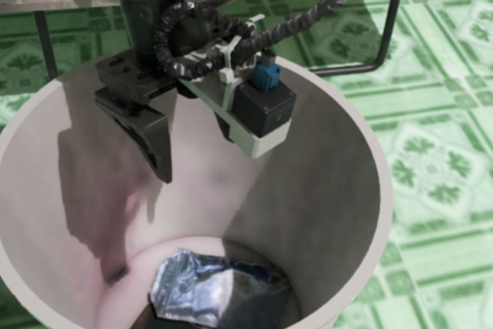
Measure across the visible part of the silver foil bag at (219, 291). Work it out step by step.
Real size ≈ 16.8 cm
Endpoints: (157, 271), (283, 313)
Size in pixels = √((283 - 157)² + (313 - 271)²) = 133 px
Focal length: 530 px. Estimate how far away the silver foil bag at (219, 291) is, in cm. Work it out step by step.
Depth = focal length · real size / size in pixels = 530 · 16.8 / 133 = 66.9 cm
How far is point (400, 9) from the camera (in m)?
1.103
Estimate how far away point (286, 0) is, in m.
1.086
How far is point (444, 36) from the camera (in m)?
1.062
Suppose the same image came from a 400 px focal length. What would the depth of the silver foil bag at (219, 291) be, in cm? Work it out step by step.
Depth = focal length · real size / size in pixels = 400 · 16.8 / 133 = 50.5 cm
